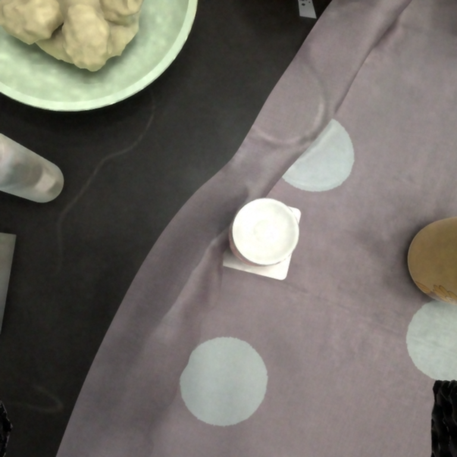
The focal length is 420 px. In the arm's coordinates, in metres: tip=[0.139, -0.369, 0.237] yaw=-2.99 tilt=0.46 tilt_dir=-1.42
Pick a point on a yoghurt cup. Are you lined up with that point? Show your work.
Yoghurt cup: at (253, 238)
Spot straight below the gripper: (220, 299)
Error right in the picture ≈ 0.024 m
Error up in the picture ≈ 0.048 m
Picture right, in the arm's axes = (cos(yaw), sin(yaw)) = (cos(-2.99), sin(-2.99)) = (-0.989, -0.151)
Picture up, in the arm's axes = (-sin(yaw), cos(yaw)) = (0.151, -0.989)
Move = error right * picture right + error up * picture up = 0.024 * (-0.989, -0.151) + 0.048 * (0.151, -0.989) = (-0.016, -0.051) m
Goal = tip + move = (0.139, -0.369) + (-0.016, -0.051) = (0.123, -0.420) m
Distance to move = sqrt((-0.016)^2 + (-0.051)^2) = 0.053 m
Lined up (within 0.02 m)? 0.053 >= 0.02, so no
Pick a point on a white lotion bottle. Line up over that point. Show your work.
White lotion bottle: at (34, 183)
Spot straight below the gripper: (220, 299)
Error right in the picture ≈ -0.137 m
Error up in the picture ≈ 0.090 m
Picture right, in the arm's axes = (cos(yaw), sin(yaw)) = (cos(-2.99), sin(-2.99)) = (-0.989, -0.151)
Picture up, in the arm's axes = (-sin(yaw), cos(yaw)) = (0.151, -0.989)
Move = error right * picture right + error up * picture up = -0.137 * (-0.989, -0.151) + 0.090 * (0.151, -0.989) = (0.149, -0.068) m
Goal = tip + move = (0.139, -0.369) + (0.149, -0.068) = (0.288, -0.437) m
Distance to move = sqrt(0.149^2 + (-0.068)^2) = 0.164 m
Lined up to begin with (within 0.02 m)? 0.164 >= 0.02, so no
